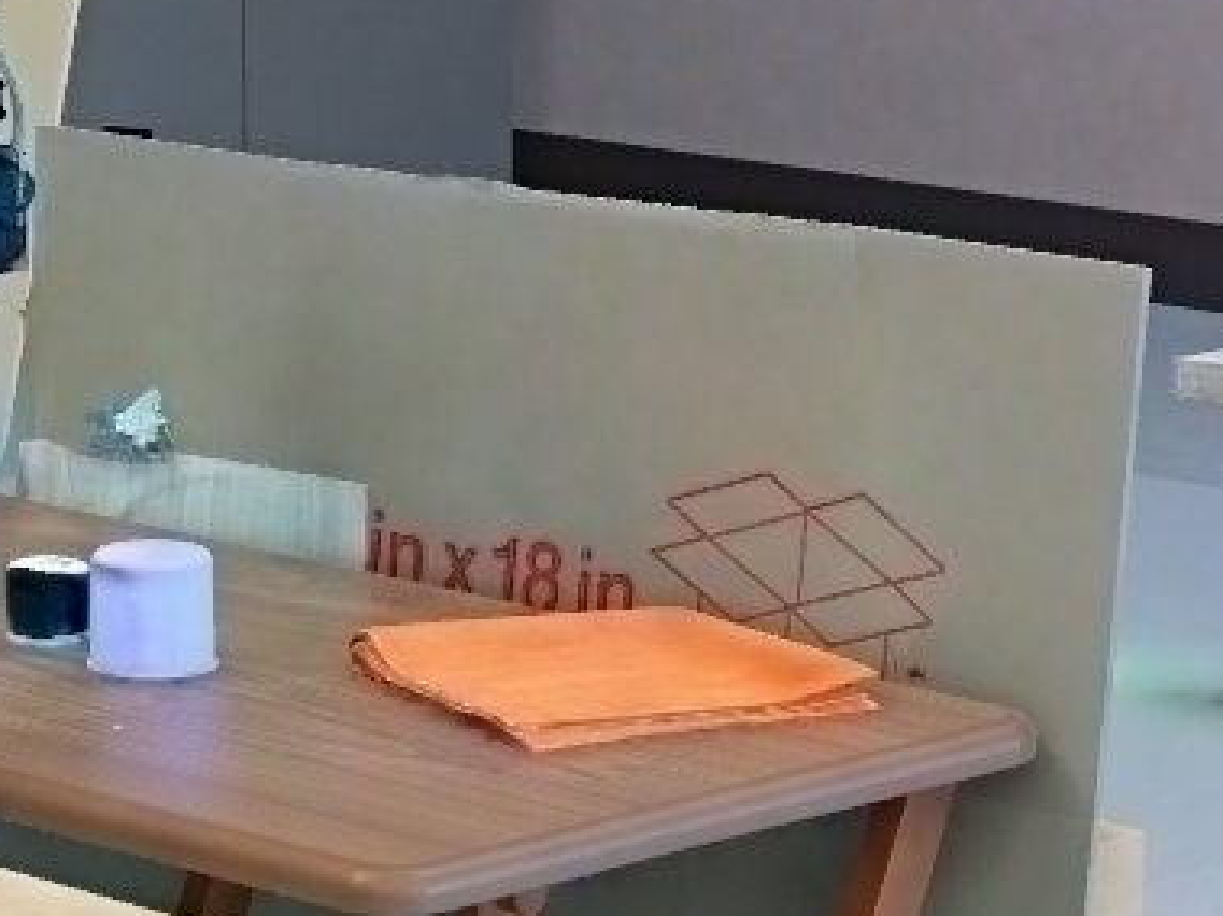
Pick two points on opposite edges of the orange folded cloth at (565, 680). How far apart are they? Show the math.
Real span ≈ 16.1 cm
Edges: (409, 692), (848, 660)
Apparent span = √((848 − 409)² + (692 − 660)²) = 440 px
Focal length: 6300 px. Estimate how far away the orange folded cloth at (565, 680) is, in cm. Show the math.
Depth = focal length × real span ÷ apparent span = 6300 × 16.1 ÷ 440 = 230.5 cm
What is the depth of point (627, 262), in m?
2.438
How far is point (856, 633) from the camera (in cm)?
236.4
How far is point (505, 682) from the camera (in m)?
2.317
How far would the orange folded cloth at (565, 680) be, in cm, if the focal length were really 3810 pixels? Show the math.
Depth = focal length × real span ÷ apparent span = 3810 × 16.1 ÷ 440 = 139.4 cm
